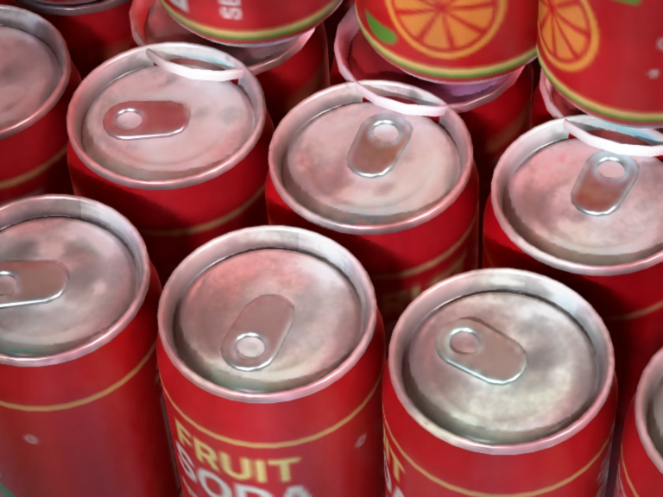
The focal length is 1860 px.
the can located at (640,150) depth ... 48.3cm
farther item, the spot at (586,398) vs the spot at (274,127) ... The spot at (274,127)
the spot at (436,1) depth from viewpoint ... 47.4cm
lens-to-spot at (472,369) distance ... 44.3cm
the spot at (450,23) z distance from camera ... 47.9cm
